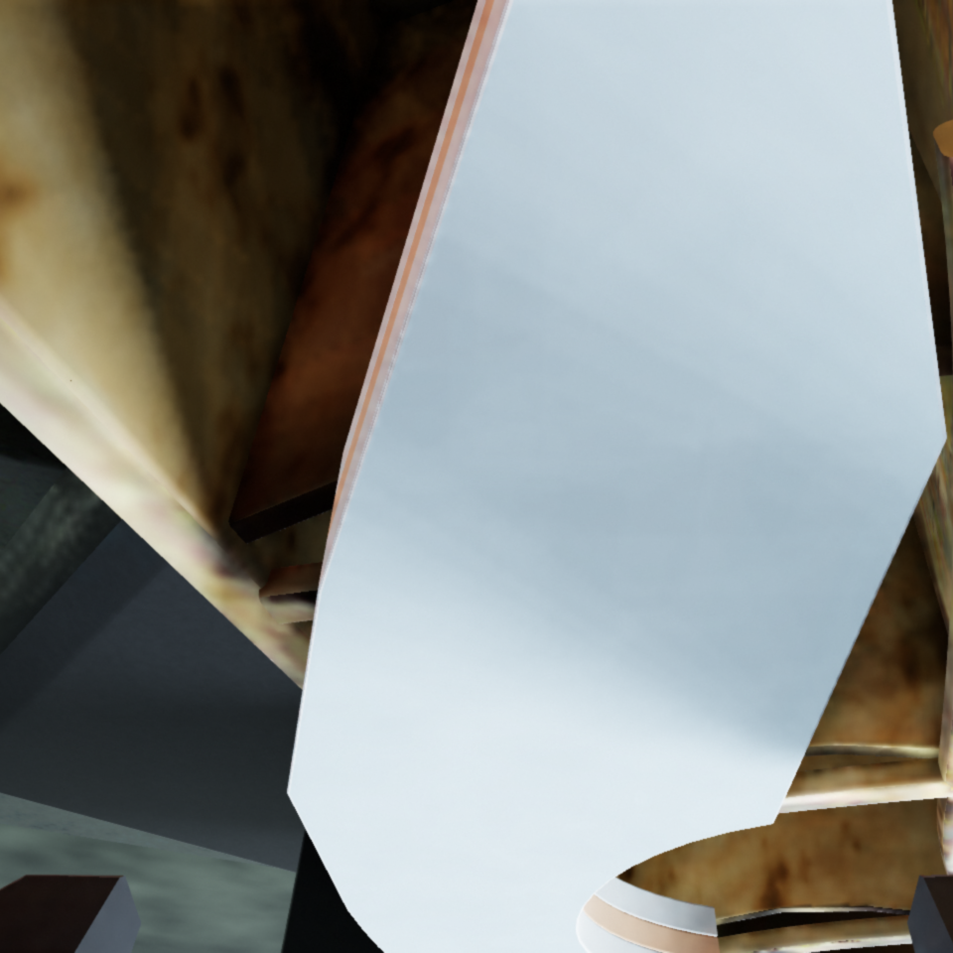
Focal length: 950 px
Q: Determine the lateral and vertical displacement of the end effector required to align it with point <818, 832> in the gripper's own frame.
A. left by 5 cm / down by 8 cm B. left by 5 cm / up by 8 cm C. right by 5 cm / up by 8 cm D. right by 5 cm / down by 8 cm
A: D. right by 5 cm / down by 8 cm
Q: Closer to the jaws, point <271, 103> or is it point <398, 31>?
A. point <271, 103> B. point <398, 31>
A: A. point <271, 103>
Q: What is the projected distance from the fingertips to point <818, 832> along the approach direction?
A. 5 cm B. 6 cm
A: B. 6 cm
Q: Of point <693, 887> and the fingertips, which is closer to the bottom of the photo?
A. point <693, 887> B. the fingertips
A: A. point <693, 887>
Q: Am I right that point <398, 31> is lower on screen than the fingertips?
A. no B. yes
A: A. no
